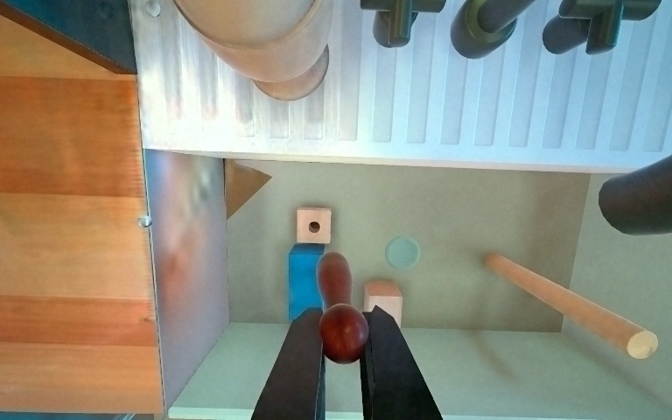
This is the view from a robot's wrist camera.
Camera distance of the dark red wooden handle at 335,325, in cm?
7.6 cm.

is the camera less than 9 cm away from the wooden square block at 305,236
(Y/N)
N.

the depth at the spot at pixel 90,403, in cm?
15.2 cm.

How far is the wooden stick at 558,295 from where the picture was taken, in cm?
15.7 cm.

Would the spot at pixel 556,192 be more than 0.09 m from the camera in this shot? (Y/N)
Y.

